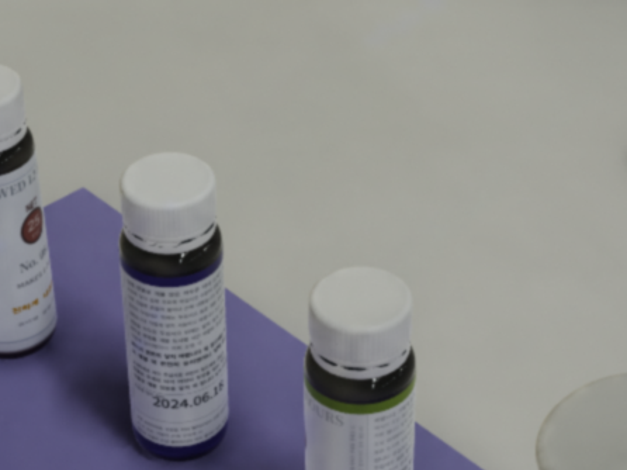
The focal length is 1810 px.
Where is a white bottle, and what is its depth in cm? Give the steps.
Pixel: (381, 425)
Edges: (305, 424), (414, 424)
Size in pixels = 414 - 305 = 109 px
True size ~ 2.3 cm
Distance = focal length * true size / size in pixels = 1810 * 2.3 / 109 = 38.2 cm
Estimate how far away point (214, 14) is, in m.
0.616
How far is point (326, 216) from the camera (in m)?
0.526
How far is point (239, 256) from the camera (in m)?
0.511
